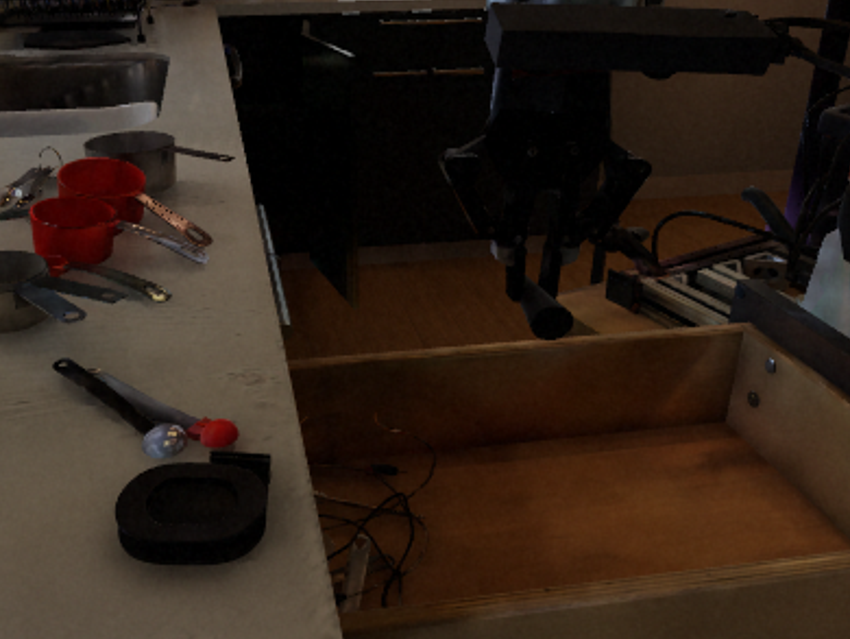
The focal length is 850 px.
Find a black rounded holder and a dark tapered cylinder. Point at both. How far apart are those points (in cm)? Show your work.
Black rounded holder: pixel (184, 496), depth ≈ 36.9 cm
Dark tapered cylinder: pixel (556, 323), depth ≈ 53.7 cm
Difference in the image plane ≈ 21.7 cm
Depth difference = 53.7 − 36.9 = 16.8 cm
Straight-line distance = √(difference in the image plane² + depth difference²) = √(21.7² + 16.8²) = 27.4 cm
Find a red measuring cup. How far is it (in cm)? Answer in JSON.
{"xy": [81, 232], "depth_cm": 62.4}
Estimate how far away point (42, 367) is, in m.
0.501
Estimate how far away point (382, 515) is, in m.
0.607
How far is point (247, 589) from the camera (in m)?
0.333
